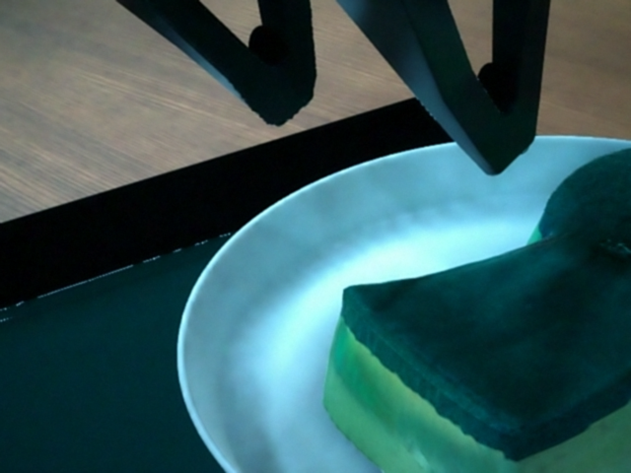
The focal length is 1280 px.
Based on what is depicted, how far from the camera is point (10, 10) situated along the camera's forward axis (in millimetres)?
769

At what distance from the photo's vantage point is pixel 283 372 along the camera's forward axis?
0.322 metres

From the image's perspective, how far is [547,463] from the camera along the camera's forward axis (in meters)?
0.253

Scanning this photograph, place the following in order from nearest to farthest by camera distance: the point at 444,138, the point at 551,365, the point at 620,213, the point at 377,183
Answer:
the point at 551,365 → the point at 620,213 → the point at 377,183 → the point at 444,138

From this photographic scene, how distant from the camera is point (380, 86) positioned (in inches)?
26.34

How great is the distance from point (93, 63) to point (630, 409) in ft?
1.631

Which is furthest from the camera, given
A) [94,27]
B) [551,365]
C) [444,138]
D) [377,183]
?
[94,27]

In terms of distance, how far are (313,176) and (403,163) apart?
0.552 feet

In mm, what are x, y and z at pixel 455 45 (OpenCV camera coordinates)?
(27, -37, 250)

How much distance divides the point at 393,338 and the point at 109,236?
0.818 ft

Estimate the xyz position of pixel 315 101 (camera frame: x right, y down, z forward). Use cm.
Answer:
(0.0, -7.0, 65.7)

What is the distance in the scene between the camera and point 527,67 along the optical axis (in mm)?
277

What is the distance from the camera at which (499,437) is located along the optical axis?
0.816 feet

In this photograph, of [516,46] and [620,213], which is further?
[620,213]

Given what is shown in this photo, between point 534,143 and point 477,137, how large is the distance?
0.114 metres

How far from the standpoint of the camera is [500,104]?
10.89 inches

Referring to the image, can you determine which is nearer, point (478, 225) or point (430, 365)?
point (430, 365)

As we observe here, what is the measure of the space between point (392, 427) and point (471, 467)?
2.6 centimetres

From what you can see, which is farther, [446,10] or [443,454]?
[443,454]

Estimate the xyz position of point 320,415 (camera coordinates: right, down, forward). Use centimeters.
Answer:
(0.1, 4.3, 30.7)

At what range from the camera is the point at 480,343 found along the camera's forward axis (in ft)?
0.882

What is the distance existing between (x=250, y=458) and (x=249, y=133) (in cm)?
35.0

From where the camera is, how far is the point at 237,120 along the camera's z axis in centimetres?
64.1
